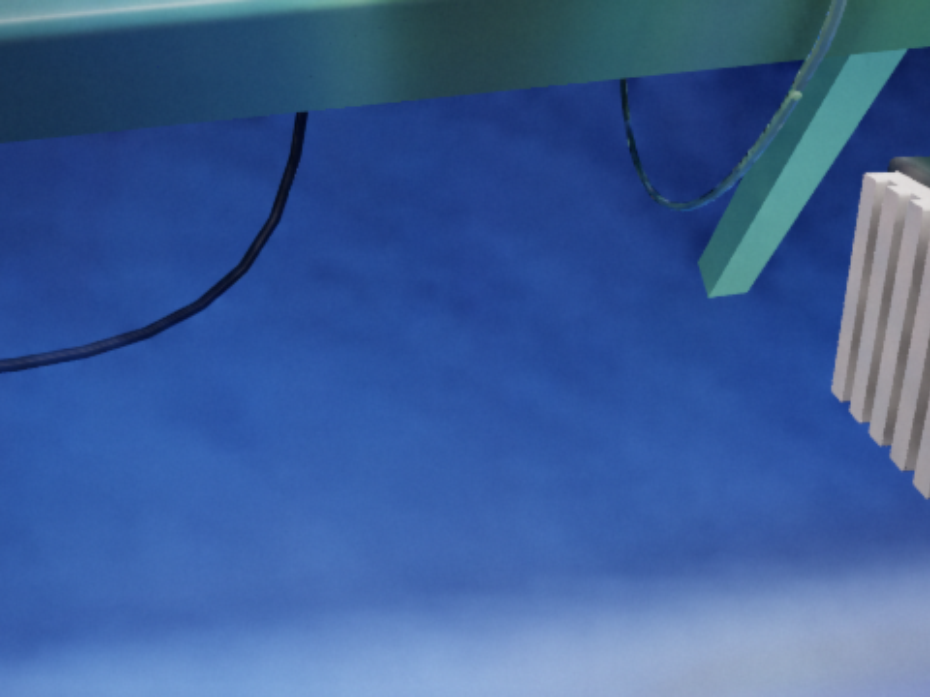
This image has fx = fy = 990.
Question: In the wrist view, how should the gripper be shifted to sit in line with the thin cable at x=826, y=30?
Answer: Right 92 millimeters, then up 8 millimeters.

Question: In the wrist view, how should the gripper be shifted to sit in line with point x=0, y=370?
Answer: Left 111 millimeters, then down 86 millimeters.

Question: Under 100 millimeters from my fingertips to the black cable at x=299, y=121? Return a boolean.
Answer: False

Question: how far in front of the tool tip is the thin cable at x=826, y=30, along the approach
Answer: 120 millimeters.

Question: Need the left-right offset of point x=723, y=184 wrt the fingertips.
Answer: Right 94 millimeters.

Question: If the gripper were to line up with point x=696, y=204, would it shift left or right?
Answer: Right.

Question: How deep is point x=0, y=370 relative to the fingertips, in the gripper's pointing direction?
Answer: 153 millimeters.

